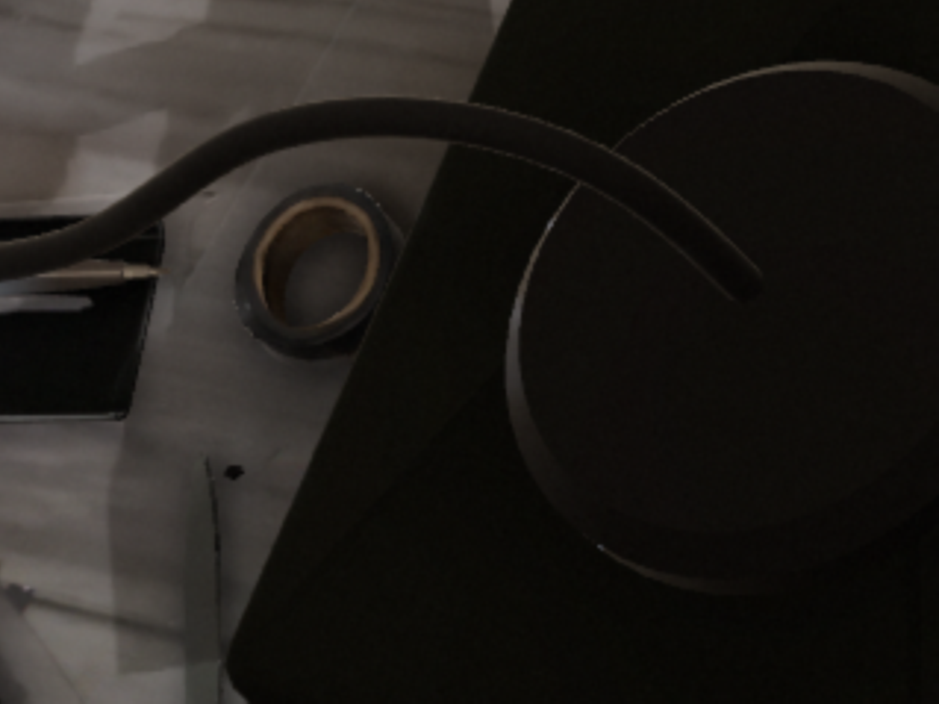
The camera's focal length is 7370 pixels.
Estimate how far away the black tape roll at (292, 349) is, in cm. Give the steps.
True size ≈ 5.4 cm
Edges: (276, 356), (351, 185)
Size in the image = √((351 − 276)² + (356 − 185)²) = 187 px
Distance from the camera = focal length × true size / size in the image = 7370 × 5.4 / 187 = 212.8 cm
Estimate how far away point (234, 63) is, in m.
2.162
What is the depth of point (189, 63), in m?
2.170
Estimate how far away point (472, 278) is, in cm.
165.3
